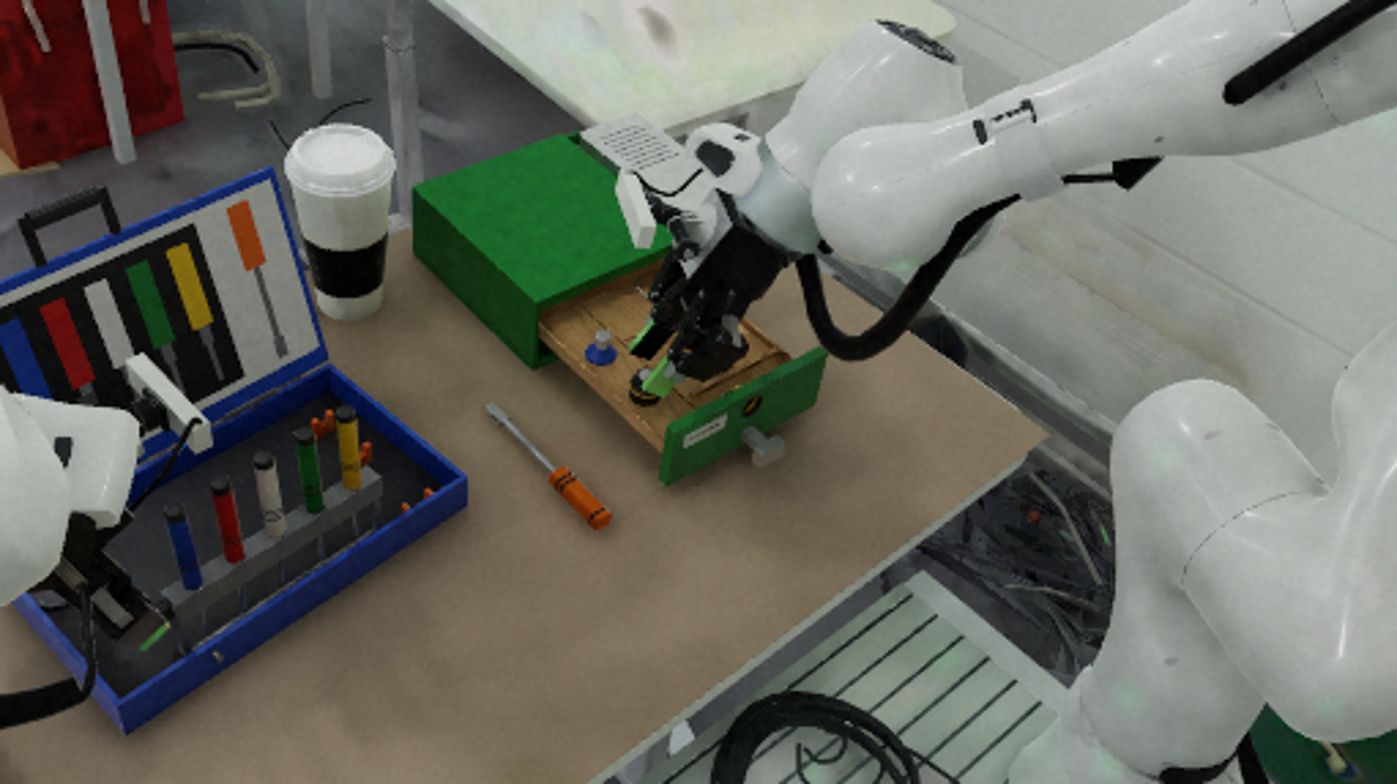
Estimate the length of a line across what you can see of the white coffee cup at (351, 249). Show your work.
Actual size ≈ 7.0 cm
Endpoints: (306, 249), (385, 249)
Size in the image = 385 − 306 = 79 px
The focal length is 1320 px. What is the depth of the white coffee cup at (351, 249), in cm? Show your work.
Depth = focal length × actual size / size in the image = 1320 × 7.0 / 79 = 117.0 cm
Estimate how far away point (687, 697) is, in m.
0.971
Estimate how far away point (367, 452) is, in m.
1.091
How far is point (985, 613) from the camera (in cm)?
219.5
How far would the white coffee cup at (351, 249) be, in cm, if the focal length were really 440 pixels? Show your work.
Depth = focal length × actual size / size in the image = 440 × 7.0 / 79 = 39.0 cm
